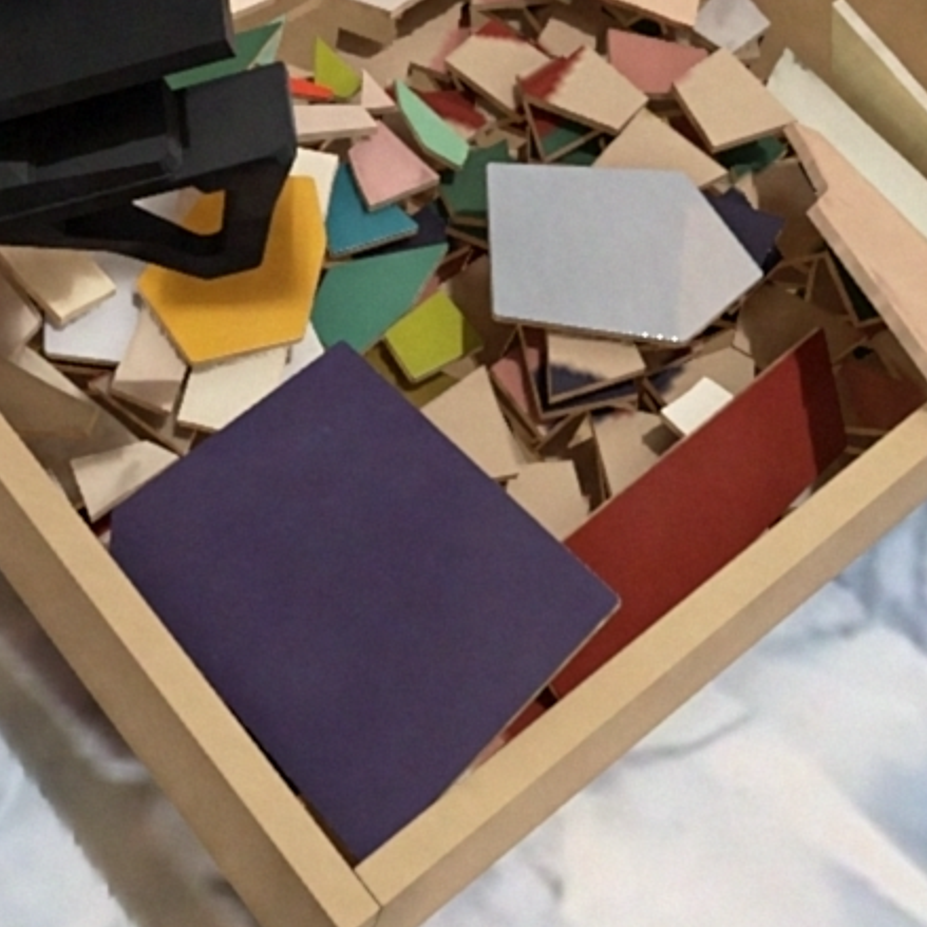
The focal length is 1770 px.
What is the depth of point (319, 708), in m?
0.37
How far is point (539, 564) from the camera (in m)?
0.37
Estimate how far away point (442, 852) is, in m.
0.35
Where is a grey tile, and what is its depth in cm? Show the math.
Location: (636, 260)
Opposite edges: (490, 250), (753, 261)
Size in pixels = √((753 - 490)² + (261 - 250)²) = 263 px
Real size ≈ 6.8 cm
Distance from the camera = focal length · real size / size in pixels = 1770 · 6.8 / 263 = 45.8 cm
